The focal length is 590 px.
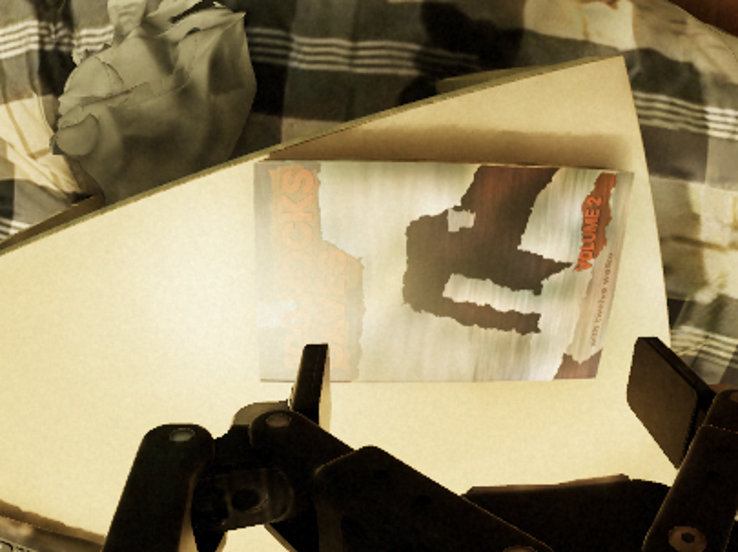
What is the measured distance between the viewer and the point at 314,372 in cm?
13.6

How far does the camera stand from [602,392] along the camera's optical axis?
317 mm

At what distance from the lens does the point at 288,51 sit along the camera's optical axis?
0.634 metres

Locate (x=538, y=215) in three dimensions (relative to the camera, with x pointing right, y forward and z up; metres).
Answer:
(0.075, 0.255, 0.027)

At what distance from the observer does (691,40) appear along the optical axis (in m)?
0.660

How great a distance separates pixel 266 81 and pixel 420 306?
1.545 feet

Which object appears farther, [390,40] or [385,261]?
[390,40]

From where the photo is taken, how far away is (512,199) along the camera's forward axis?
9.95 inches

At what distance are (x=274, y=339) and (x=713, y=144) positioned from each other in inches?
24.39

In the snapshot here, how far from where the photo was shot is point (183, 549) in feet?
0.266

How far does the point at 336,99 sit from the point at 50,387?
0.453 meters

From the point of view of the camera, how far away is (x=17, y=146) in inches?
26.52

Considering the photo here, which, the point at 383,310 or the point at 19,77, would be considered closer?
the point at 383,310

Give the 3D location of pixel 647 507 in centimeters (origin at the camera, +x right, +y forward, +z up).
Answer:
(4.6, 8.6, -3.8)

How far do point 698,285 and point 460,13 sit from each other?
1.532 ft

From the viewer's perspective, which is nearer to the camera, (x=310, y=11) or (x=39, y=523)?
(x=39, y=523)

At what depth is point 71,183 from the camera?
27.96 inches
